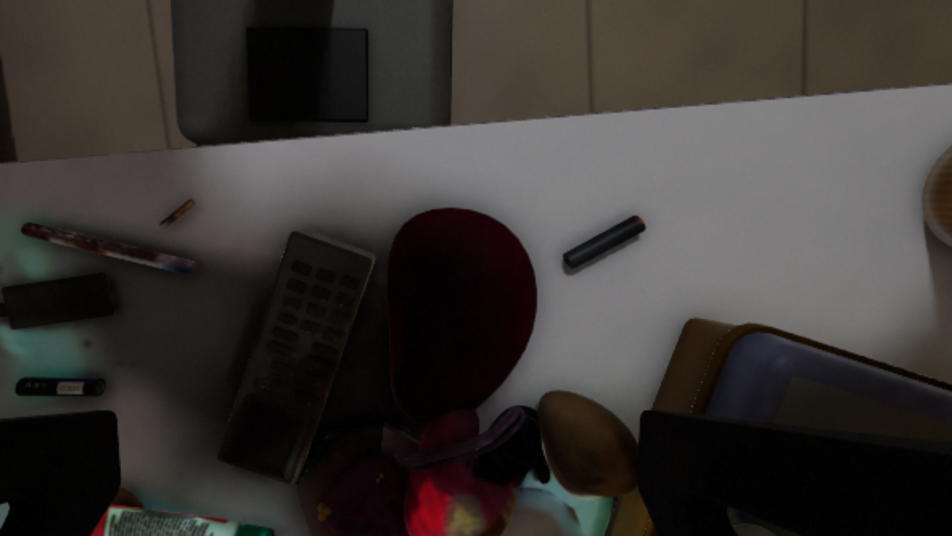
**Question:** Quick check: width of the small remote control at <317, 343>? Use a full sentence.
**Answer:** In reality, the small remote control at <317, 343> is 46mm wide.

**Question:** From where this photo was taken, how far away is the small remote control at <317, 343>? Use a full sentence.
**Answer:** Judging by eye, the small remote control at <317, 343> is 240mm from the camera.

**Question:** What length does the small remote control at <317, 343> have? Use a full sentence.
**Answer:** The real-world length of the small remote control at <317, 343> comes to approximately 135mm.

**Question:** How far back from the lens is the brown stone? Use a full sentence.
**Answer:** Measured from the camera, the brown stone is 232mm away.

